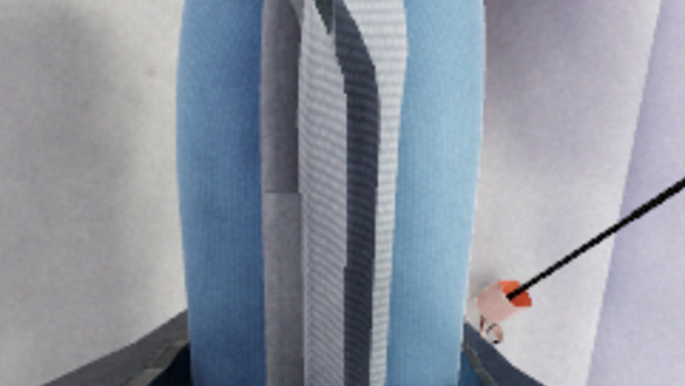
Looking at pixel 683,109 and pixel 41,316, the one further back is pixel 683,109.
Pixel 683,109 and pixel 41,316 sit about 0.92 meters from each other.
The distance of pixel 672,151 from pixel 422,268 is about 0.94 meters.
In this image, the depth of pixel 89,344 is roughly 0.22 meters.
Looking at pixel 464,80 and pixel 672,151, the one further back is pixel 672,151.
In the real scene, pixel 464,112 and pixel 89,344 are separated by 0.18 meters, point to point.
Pixel 422,268 appears at a camera distance of 0.09 meters.
